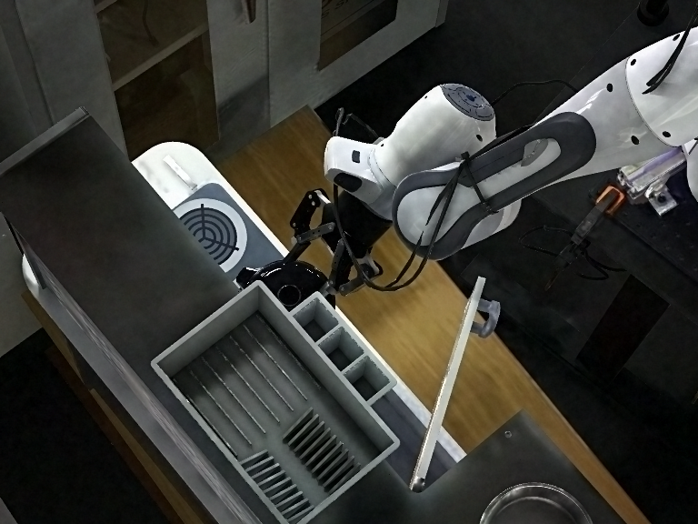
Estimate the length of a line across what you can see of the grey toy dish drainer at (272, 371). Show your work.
Physical size ≈ 23.5 cm
Endpoints: (220, 308), (360, 478)
Size in the image = √((360 − 220)² + (478 − 308)²) = 220 px
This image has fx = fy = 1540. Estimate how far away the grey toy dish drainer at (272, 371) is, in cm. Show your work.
Distance = focal length × physical size ÷ size in the image = 1540 × 23.5 ÷ 220 = 164.5 cm
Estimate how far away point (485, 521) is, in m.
1.61
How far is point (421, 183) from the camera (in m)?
1.70
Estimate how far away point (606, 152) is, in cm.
162.4
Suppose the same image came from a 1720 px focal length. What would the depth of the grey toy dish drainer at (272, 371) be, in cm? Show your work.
Distance = focal length × physical size ÷ size in the image = 1720 × 23.5 ÷ 220 = 183.7 cm
